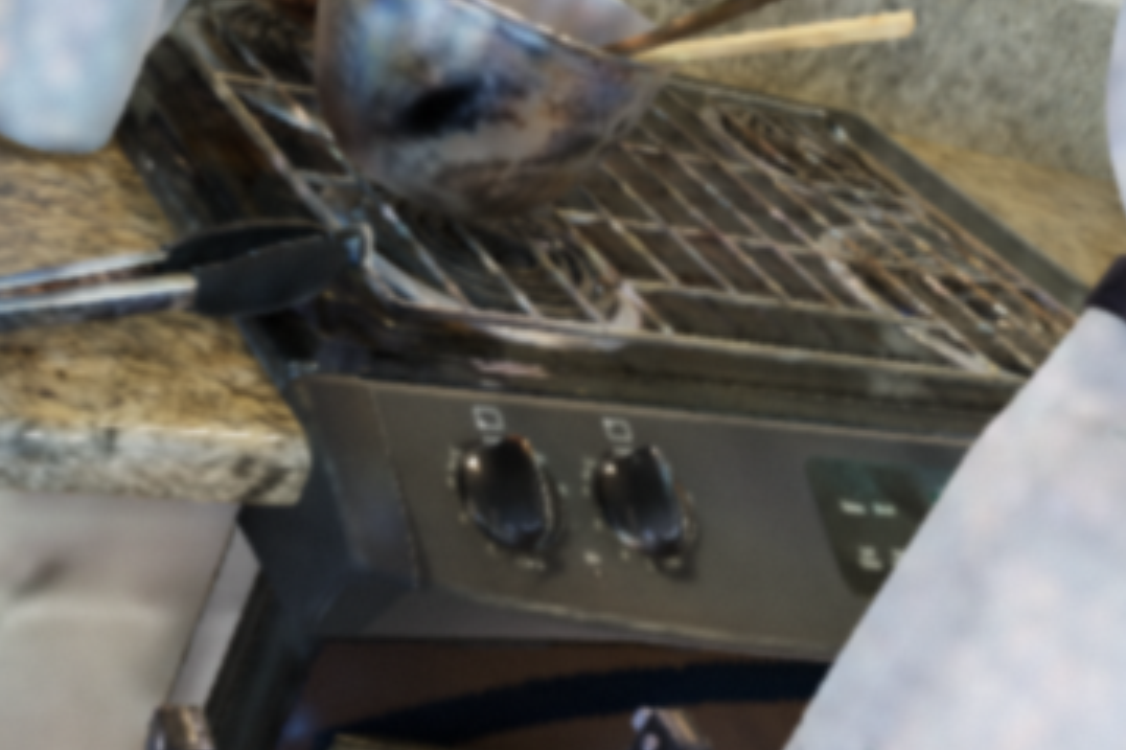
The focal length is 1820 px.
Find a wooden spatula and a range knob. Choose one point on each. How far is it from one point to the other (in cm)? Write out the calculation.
Wooden spatula: pixel (744, 1), depth ≈ 82.8 cm
Range knob: pixel (653, 522), depth ≈ 83.9 cm
Difference across the image ≈ 24.0 cm
Depth difference = 83.9 - 82.8 = 1.1 cm
Distance = √(difference across the image² + depth difference²) = √(24.0² + 1.1²) = 24.0 cm
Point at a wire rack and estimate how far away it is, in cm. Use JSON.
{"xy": [268, 145], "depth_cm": 97.8}
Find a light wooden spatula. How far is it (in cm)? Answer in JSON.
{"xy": [688, 48], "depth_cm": 94.0}
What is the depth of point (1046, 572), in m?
0.365
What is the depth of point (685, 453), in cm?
89.6
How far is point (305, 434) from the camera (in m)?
0.793
